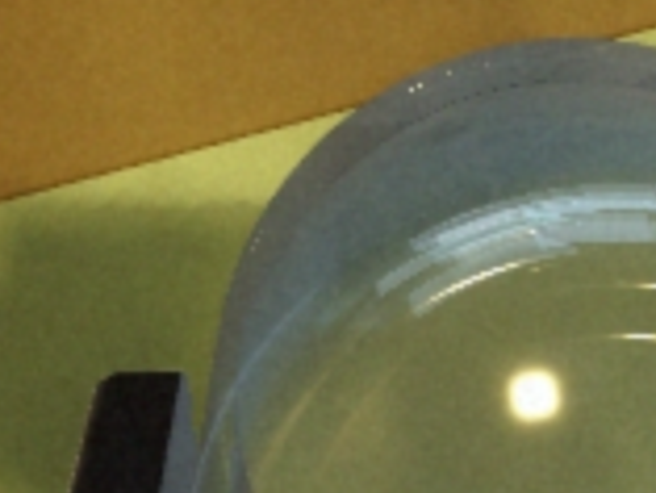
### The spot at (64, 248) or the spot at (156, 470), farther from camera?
The spot at (64, 248) is further.

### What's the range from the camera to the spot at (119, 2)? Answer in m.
The camera is 0.206 m from the spot at (119, 2).

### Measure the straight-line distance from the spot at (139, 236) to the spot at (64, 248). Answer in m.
Roughly 0.008 m in a straight line.

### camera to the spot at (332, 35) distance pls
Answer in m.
Estimated at 0.205 m.

